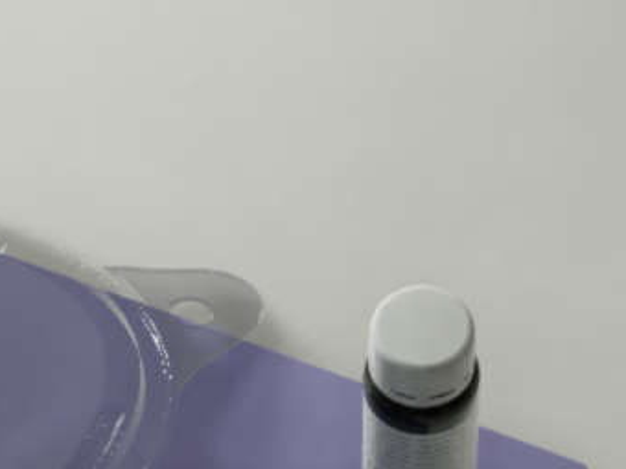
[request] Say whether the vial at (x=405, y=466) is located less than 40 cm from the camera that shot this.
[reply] No.
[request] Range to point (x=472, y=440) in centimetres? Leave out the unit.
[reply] 97
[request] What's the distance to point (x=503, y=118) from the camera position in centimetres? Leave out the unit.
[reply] 107
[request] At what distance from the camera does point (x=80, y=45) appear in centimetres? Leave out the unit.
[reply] 108
